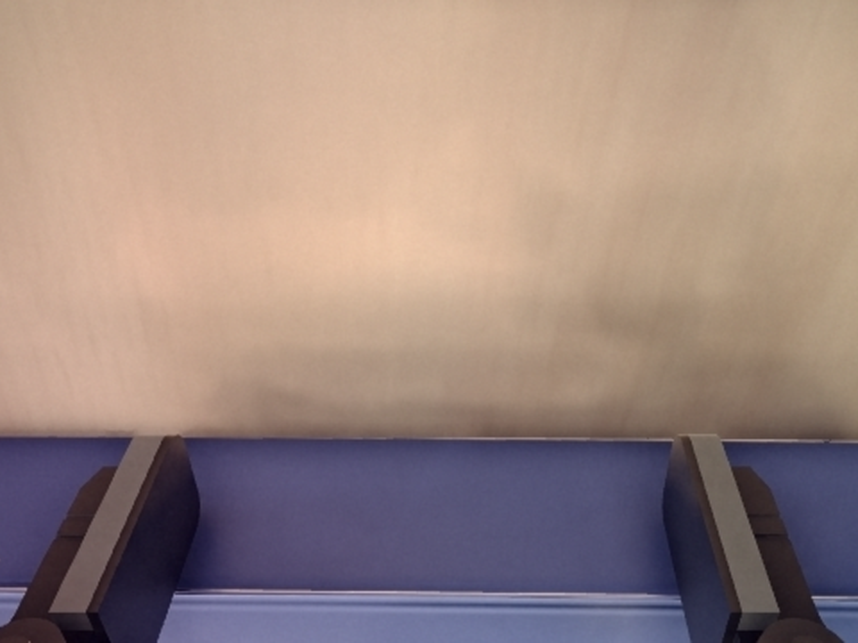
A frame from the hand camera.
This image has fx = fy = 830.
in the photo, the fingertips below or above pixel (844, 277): Below.
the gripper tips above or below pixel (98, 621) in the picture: Above.
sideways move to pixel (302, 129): Left: 0.7 inches.
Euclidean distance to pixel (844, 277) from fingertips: 3.1 inches.
